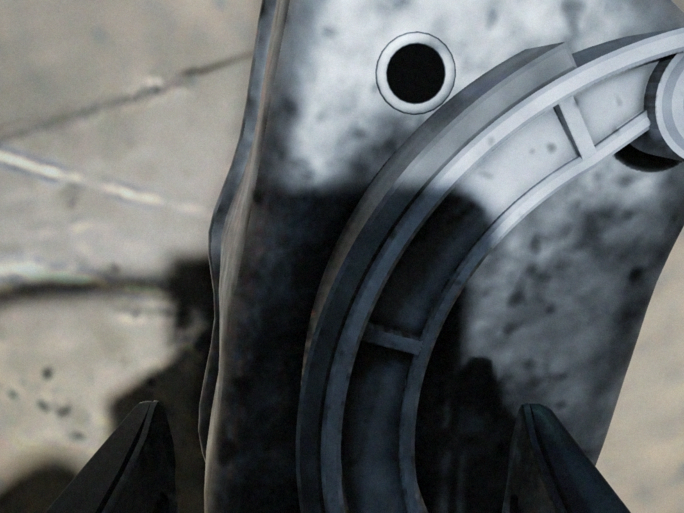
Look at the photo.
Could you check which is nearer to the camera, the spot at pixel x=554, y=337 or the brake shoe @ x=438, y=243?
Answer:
the brake shoe @ x=438, y=243
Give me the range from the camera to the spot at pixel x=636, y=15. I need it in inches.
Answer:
4.8 in
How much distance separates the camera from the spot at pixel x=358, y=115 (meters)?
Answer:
0.126 m
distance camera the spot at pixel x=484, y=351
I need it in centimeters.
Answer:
13.7 cm
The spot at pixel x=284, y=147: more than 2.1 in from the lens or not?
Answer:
yes
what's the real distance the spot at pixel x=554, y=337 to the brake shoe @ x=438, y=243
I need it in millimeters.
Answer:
38 mm
